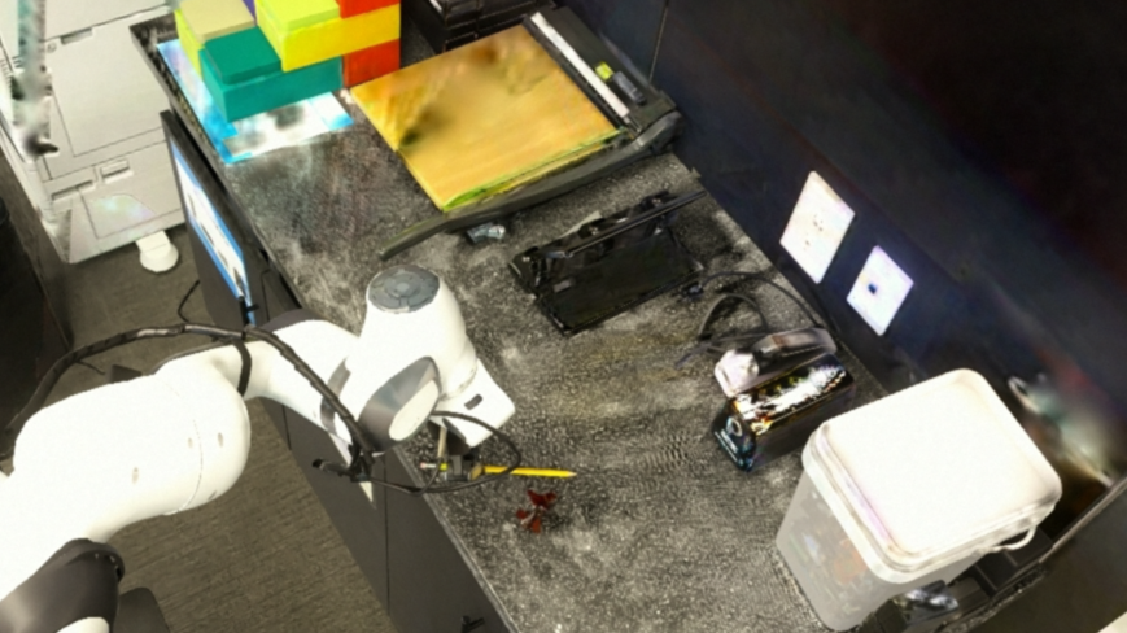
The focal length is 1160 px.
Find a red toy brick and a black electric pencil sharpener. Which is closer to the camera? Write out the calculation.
Red toy brick: at (375, 64), depth ≈ 183.7 cm
Black electric pencil sharpener: at (765, 426), depth ≈ 145.1 cm
Depths: 145.1 < 183.7
Answer: black electric pencil sharpener
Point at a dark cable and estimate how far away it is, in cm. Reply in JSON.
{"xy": [686, 357], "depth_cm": 152.0}
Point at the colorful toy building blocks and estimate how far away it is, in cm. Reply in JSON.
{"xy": [236, 57], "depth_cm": 173.3}
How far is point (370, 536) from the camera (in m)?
2.000
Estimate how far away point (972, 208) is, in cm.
133.9
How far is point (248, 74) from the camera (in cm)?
172.9
